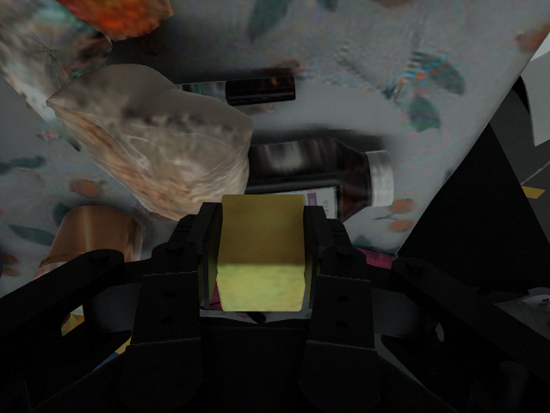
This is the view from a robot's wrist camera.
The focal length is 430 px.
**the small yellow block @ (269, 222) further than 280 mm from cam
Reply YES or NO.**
NO

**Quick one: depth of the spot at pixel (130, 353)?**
69 mm

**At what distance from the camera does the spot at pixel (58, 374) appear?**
97 mm

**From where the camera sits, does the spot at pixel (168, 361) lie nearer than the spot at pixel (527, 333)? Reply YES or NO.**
YES

